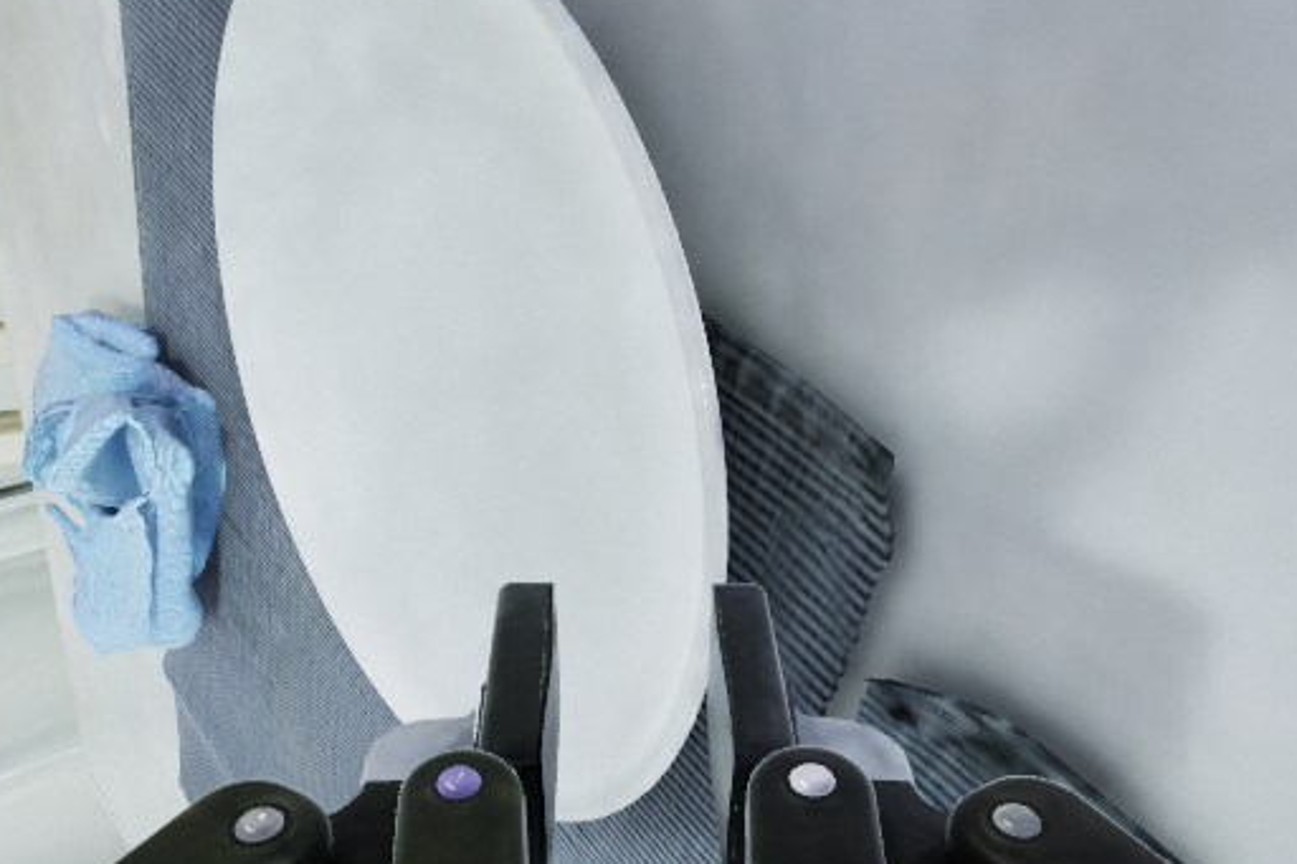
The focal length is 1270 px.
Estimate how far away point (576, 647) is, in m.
0.279
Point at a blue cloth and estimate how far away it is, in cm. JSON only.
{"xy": [173, 477], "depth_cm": 41.1}
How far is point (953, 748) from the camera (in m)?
0.202
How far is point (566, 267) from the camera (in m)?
0.241
